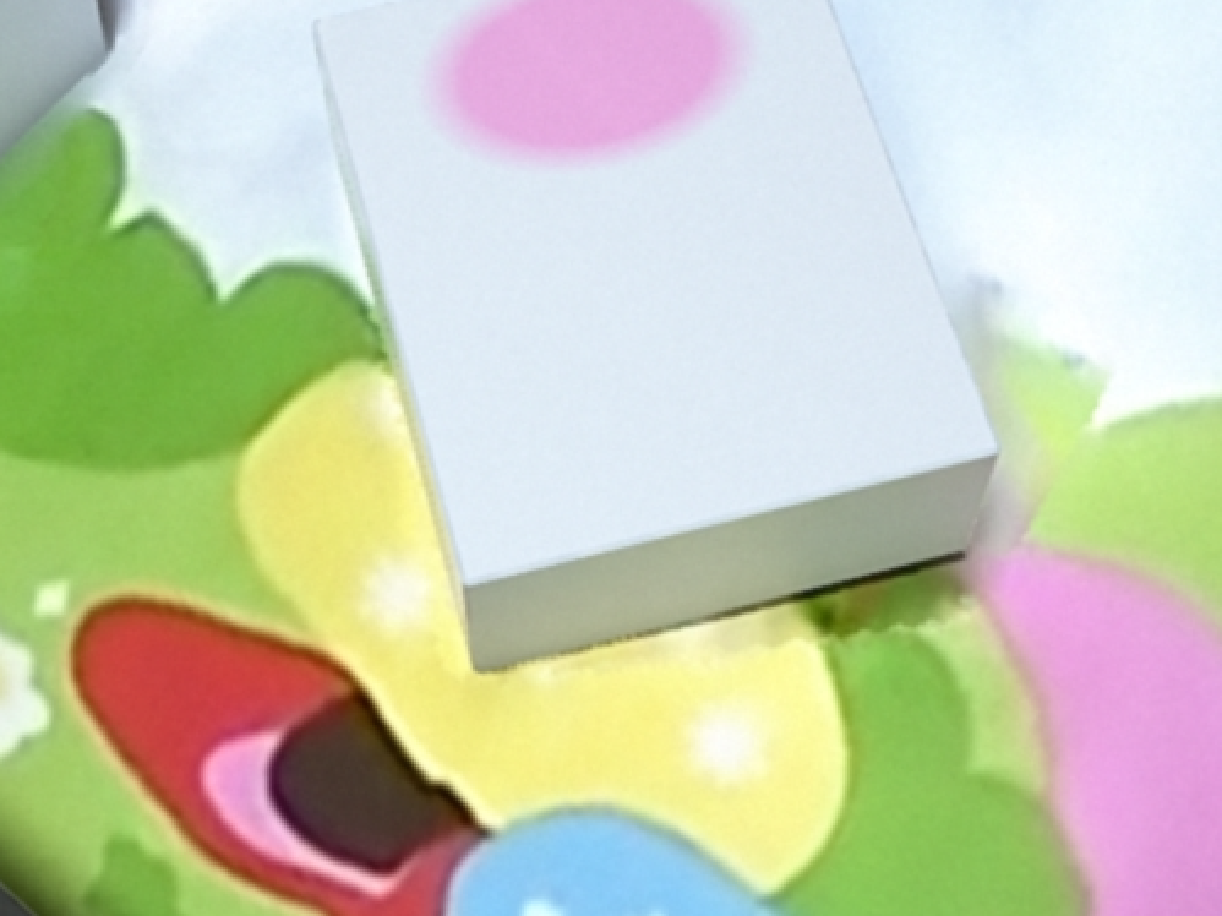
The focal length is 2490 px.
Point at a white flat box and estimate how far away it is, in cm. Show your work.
Pixel: (782, 344)
Opposite edges: (387, 352), (910, 213)
Span in pixels = √((910 - 387)² + (352 - 213)²) = 541 px
True span ≈ 6.5 cm
Distance = focal length × true span / span in pixels = 2490 × 6.5 / 541 = 29.9 cm
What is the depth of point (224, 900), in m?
0.291
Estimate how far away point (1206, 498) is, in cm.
31.5
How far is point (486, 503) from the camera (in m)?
0.285
